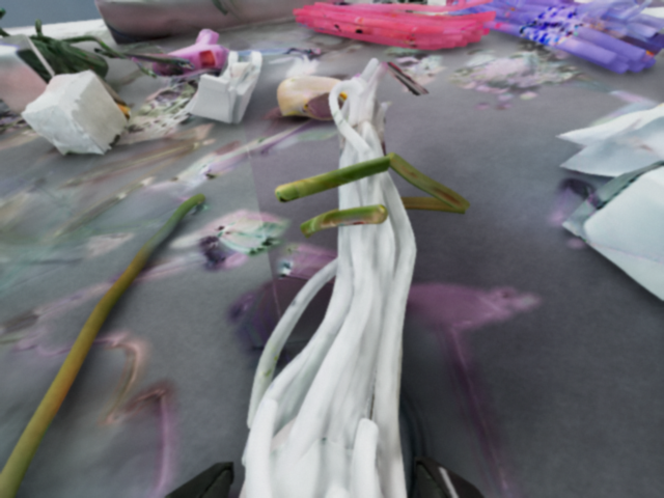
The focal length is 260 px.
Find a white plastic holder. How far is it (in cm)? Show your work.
Location: (234, 99)
Opposite edges: (204, 74), (251, 94)
Span in pixels = sqrt((251 - 204)^2 + (94 - 74)^2) = 51 px
Real span ≈ 4.9 cm
Depth = focal length * real span / span in pixels = 260 * 4.9 / 51 = 25.0 cm
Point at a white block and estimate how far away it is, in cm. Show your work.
Location: (88, 105)
Opposite edges: (53, 144), (107, 85)
Span in pixels = sqrt((107 - 53)^2 + (144 - 85)^2) = 80 px
Real span ≈ 7.4 cm
Depth = focal length * real span / span in pixels = 260 * 7.4 / 80 = 24.1 cm
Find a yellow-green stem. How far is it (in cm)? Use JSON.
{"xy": [444, 202], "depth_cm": 13.9}
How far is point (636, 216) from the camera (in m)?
0.135
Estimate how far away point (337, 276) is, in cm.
10.9
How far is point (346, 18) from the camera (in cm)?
38.8
